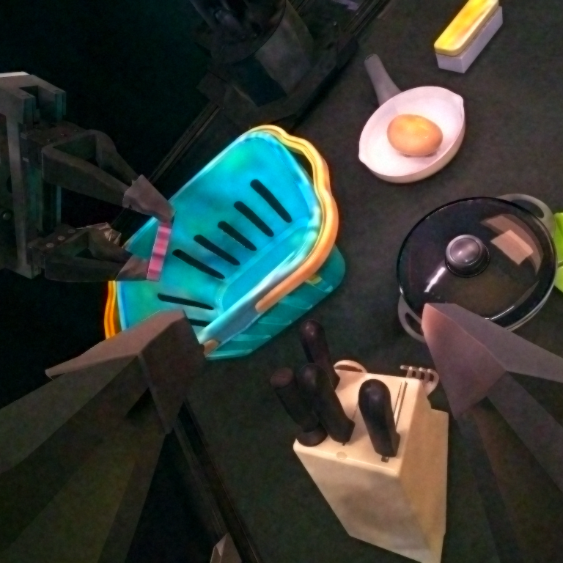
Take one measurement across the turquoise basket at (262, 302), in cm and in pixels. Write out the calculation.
Actual size ≈ 19.3 cm
Edges: (171, 197), (283, 329)
Size in pixels = √((283 - 171)² + (329 - 197)²) = 173 px
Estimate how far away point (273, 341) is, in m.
0.418
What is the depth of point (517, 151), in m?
0.349
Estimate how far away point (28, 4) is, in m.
0.450
